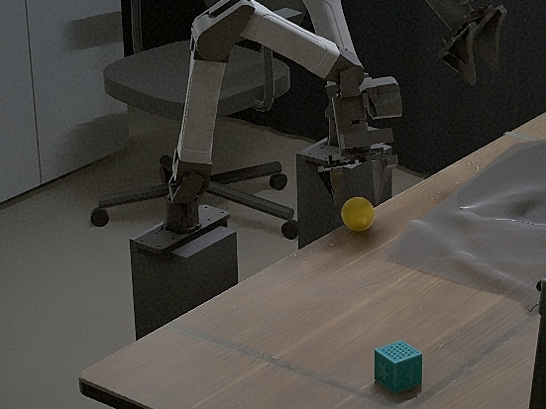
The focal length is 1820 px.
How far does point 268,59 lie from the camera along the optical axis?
5.080 metres

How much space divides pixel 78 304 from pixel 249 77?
0.826 m

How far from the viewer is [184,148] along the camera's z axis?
3257mm

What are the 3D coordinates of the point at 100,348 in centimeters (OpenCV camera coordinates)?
(-45.3, 37.8, 478.4)

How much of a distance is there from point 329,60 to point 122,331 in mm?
1821

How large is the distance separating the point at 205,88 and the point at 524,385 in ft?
2.669

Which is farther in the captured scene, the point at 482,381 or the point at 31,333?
the point at 31,333

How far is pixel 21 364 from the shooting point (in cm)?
471.2

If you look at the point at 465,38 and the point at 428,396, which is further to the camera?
the point at 465,38

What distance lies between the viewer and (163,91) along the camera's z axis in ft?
16.928

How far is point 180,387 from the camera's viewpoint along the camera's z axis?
9.304 feet

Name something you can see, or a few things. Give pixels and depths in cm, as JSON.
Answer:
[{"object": "yellow lemon", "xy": [362, 210], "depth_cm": 331.0}, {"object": "teal block", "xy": [400, 367], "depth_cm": 278.8}]

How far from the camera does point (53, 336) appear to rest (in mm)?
4852

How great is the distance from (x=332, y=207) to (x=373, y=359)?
32.47 inches

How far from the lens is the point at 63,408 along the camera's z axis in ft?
14.776

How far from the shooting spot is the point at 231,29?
3.160 metres

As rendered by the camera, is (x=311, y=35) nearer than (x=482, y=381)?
No

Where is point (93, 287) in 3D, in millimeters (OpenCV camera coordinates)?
(-504, 234, 5109)
